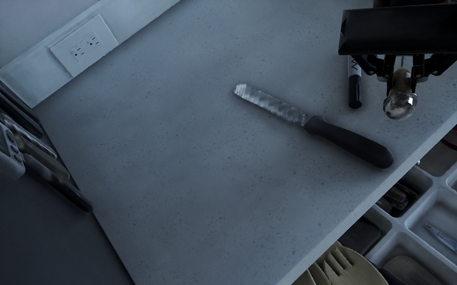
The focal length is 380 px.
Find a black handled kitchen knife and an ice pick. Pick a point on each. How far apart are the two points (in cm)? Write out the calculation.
Black handled kitchen knife: pixel (316, 126), depth ≈ 55.2 cm
Ice pick: pixel (403, 101), depth ≈ 46.6 cm
Gap in the image plane ≈ 9.2 cm
Depth gap = 55.2 − 46.6 = 8.6 cm
Total distance = √(gap in the image plane² + depth gap²) = √(9.2² + 8.6²) = 12.6 cm
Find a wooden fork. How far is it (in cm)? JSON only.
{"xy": [367, 272], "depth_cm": 53.0}
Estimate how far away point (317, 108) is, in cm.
59.4
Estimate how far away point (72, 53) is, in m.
0.799
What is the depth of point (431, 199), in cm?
59.1
